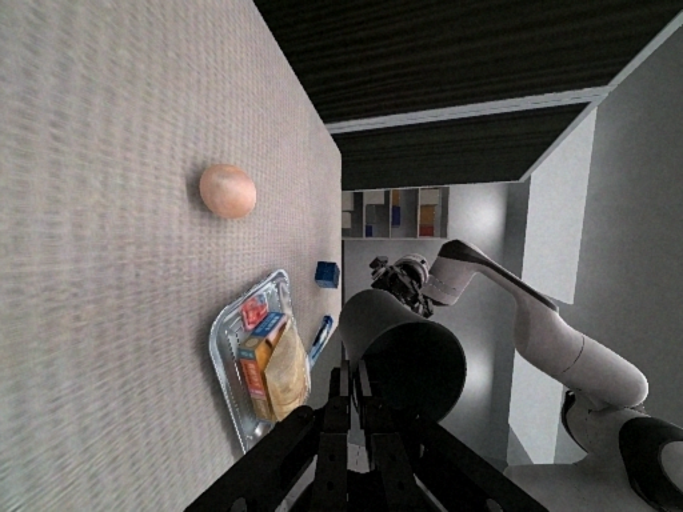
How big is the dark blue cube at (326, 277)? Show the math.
Physical span ≈ 7.7 cm
Edge pixels: (326, 287), (328, 261)
Span in the image = sqrt((328 - 326)^2 + (287 - 261)^2) = 26 px
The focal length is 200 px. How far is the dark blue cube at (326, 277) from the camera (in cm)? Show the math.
Distance from the camera = focal length * physical span / span in the image = 200 * 7.7 / 26 = 59.2 cm
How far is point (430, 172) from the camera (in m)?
1.27
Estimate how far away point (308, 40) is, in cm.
68.0
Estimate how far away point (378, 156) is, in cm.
118.1
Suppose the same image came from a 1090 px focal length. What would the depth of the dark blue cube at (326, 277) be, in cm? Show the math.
Distance from the camera = focal length * physical span / span in the image = 1090 * 7.7 / 26 = 322.8 cm
